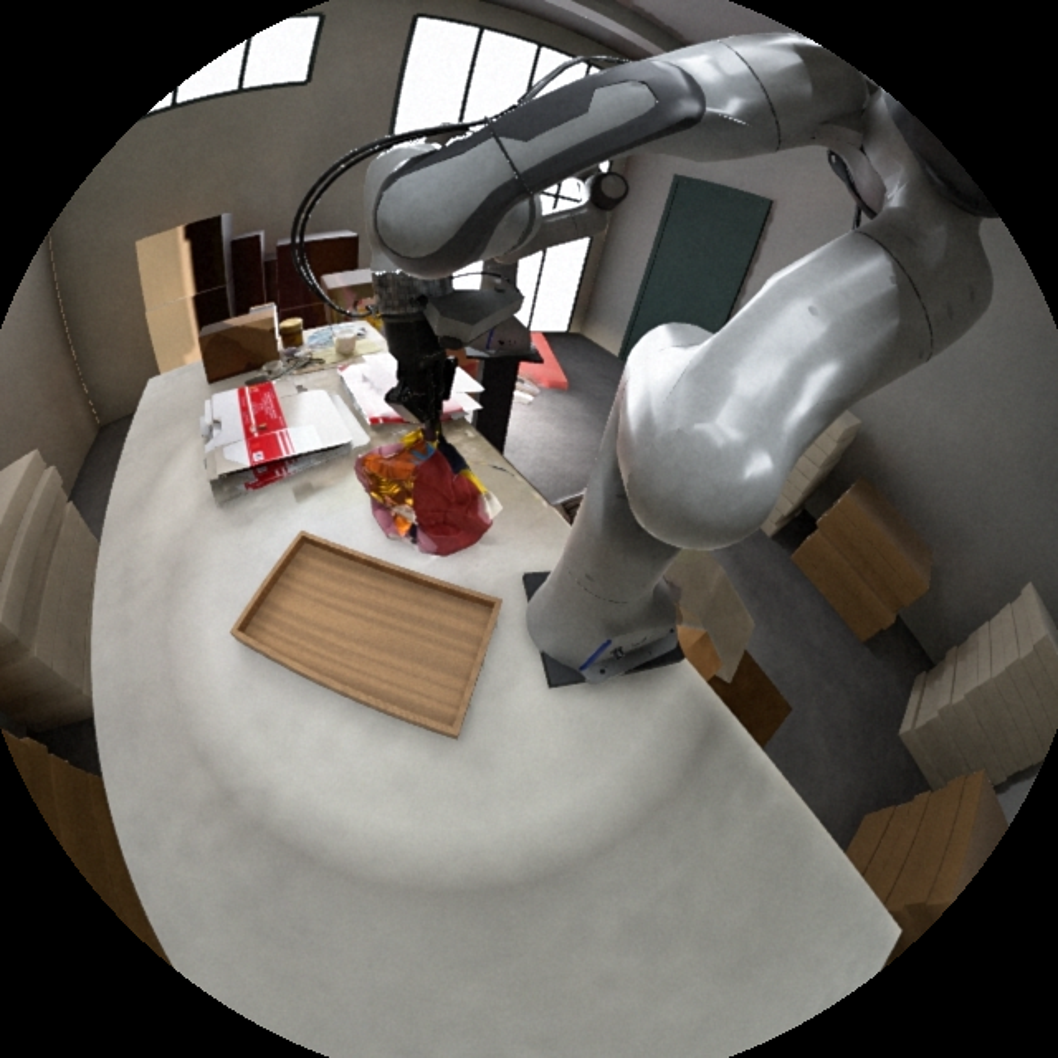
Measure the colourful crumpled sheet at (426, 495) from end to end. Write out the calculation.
True size ≈ 18.0 cm
Edges: (393, 445), (462, 549)
Size in pixels = sqrt((462 - 393)^2 + (549 - 445)^2) = 125 px
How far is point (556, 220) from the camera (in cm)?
81.5
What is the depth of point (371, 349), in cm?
100.8
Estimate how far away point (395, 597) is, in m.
0.496
